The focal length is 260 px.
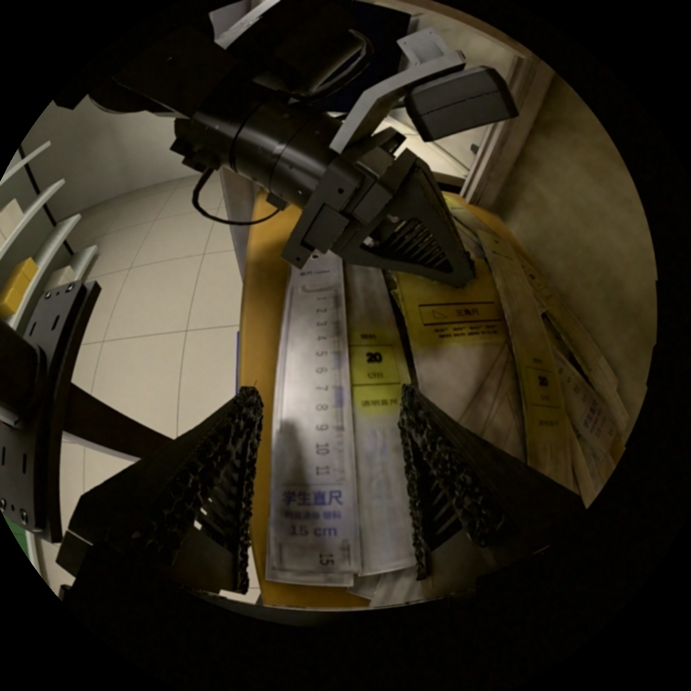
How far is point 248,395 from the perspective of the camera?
0.088 m

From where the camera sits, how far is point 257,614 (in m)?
0.020

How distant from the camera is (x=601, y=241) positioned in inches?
6.40

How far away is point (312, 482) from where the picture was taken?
0.100m

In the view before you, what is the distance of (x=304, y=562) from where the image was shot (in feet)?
0.263

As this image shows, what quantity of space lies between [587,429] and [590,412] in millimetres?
14

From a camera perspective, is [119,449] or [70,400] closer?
[70,400]

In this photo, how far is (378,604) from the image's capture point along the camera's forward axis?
0.258ft

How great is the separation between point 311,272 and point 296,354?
64 millimetres

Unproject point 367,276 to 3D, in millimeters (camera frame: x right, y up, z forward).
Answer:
(15, 47, 175)

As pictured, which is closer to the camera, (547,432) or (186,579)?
(186,579)

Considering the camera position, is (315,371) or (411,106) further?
(315,371)

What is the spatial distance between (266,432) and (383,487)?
0.062 m

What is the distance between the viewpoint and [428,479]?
0.077 metres

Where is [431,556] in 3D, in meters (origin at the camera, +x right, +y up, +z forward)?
(0.027, -0.067, 0.062)

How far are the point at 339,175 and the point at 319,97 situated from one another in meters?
0.086

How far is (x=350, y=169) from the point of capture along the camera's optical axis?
80 millimetres
